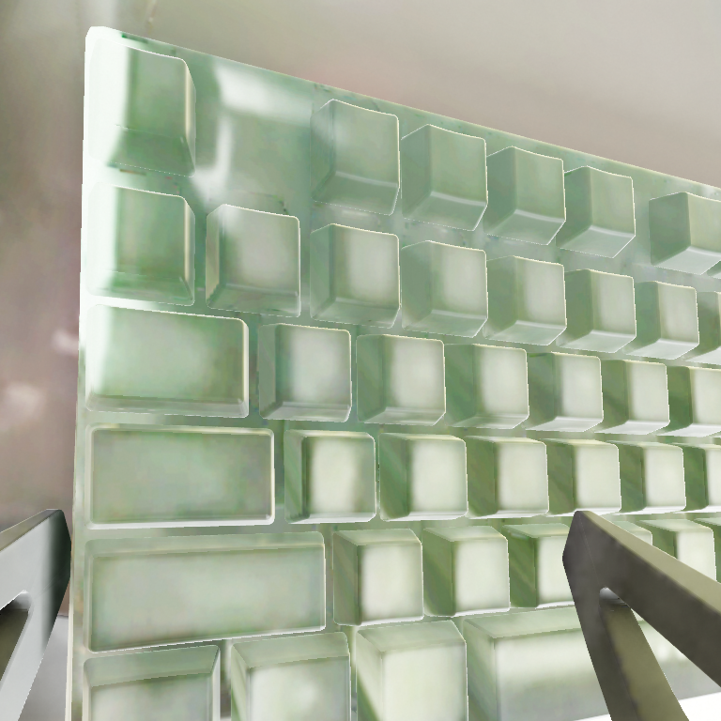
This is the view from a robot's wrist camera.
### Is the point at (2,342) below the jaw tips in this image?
No.

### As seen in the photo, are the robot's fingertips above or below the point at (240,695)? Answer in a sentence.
The robot's fingertips appear above the point at (240,695) in the photo.

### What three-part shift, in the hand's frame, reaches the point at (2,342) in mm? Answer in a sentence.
The move is 64 mm to the left, 35 mm up and 19 mm forward.

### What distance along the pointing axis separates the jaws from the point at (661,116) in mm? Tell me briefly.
Around 109 mm forward.

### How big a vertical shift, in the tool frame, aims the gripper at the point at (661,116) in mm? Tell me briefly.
About 75 mm up.

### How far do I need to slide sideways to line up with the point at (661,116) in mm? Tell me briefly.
Just about 113 mm to the right.

